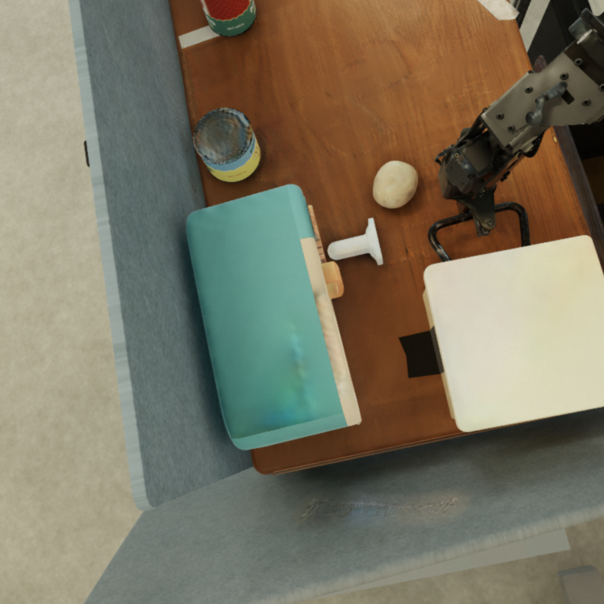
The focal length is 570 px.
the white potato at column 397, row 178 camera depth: 597 mm
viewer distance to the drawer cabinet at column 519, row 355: 483 mm
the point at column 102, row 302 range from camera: 1347 mm
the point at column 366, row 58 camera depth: 666 mm
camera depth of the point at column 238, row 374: 455 mm
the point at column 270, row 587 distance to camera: 443 mm
